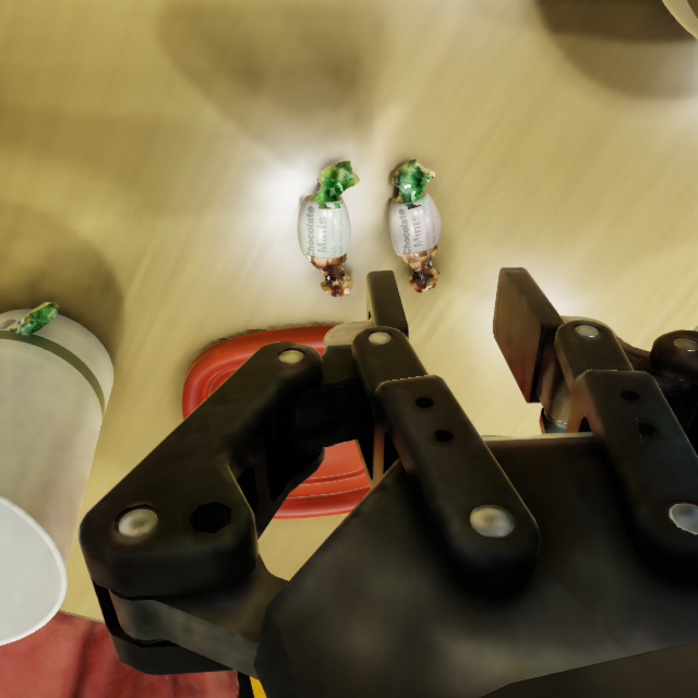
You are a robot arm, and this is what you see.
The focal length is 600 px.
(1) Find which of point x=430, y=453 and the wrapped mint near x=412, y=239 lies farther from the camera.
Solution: The wrapped mint near x=412, y=239 lies farther out.
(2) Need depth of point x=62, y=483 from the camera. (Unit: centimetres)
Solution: Depth: 19.6 centimetres.
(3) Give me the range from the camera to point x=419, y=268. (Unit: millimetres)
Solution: That's 248 millimetres.
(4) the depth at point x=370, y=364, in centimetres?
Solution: The camera is 11.6 centimetres from point x=370, y=364.
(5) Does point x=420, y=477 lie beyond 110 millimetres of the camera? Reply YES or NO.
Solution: NO.
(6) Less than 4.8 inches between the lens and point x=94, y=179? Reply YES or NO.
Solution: NO.
